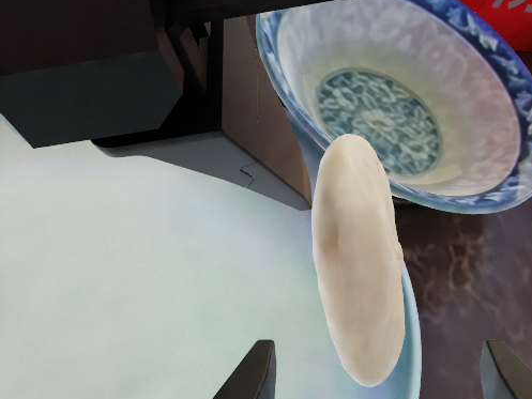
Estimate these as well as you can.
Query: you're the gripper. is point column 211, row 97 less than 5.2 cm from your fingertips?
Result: No
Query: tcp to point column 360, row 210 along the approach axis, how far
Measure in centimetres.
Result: 5.4 cm
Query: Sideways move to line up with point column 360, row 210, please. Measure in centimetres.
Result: Left: 0.3 cm
